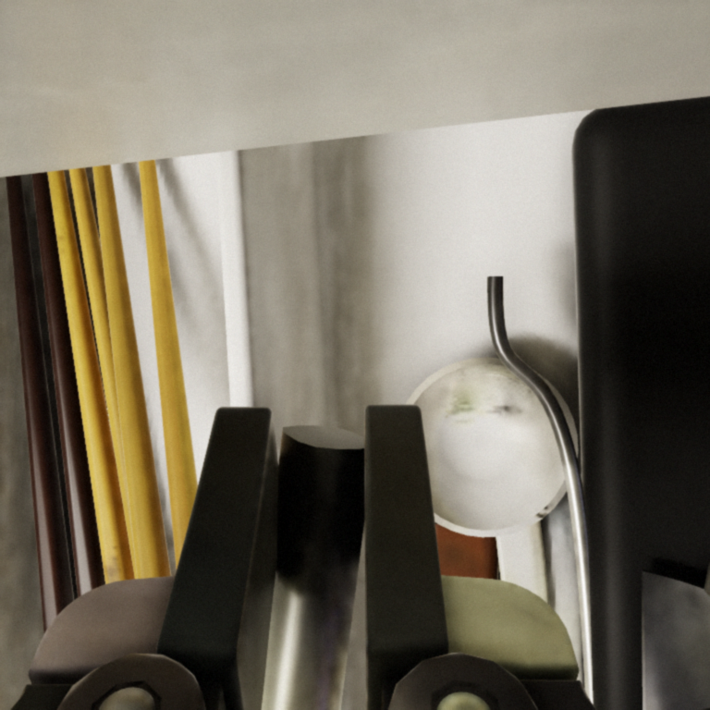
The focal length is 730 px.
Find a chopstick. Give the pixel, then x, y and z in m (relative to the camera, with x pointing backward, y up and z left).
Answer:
(55, 543), at (-0.192, -0.049, 0.079)

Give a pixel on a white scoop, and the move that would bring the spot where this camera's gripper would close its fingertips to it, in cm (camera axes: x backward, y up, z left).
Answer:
(514, 426), offset (-6.4, -0.1, -4.0)

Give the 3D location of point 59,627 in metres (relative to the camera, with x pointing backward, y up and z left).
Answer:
(-0.069, -0.026, 0.028)

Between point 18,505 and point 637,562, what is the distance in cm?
15.7

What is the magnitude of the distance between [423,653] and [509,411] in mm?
105

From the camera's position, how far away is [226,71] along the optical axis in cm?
3.4

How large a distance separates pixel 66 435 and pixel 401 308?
0.093 meters

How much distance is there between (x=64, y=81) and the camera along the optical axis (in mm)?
34

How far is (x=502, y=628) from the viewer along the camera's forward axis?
0.068m

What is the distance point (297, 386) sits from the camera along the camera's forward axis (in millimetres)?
158

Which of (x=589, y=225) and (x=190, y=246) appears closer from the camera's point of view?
(x=589, y=225)

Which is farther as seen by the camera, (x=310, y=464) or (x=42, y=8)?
(x=310, y=464)

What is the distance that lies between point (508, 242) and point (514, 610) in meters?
0.109

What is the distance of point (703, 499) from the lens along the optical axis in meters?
0.138

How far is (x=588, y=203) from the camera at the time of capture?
142 millimetres

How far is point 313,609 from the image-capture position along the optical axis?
0.315ft

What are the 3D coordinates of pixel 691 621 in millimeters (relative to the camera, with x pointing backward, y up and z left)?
(-137, -50, -63)

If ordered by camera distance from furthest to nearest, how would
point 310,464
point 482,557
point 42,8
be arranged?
point 482,557
point 310,464
point 42,8

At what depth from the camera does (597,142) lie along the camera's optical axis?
13.9cm
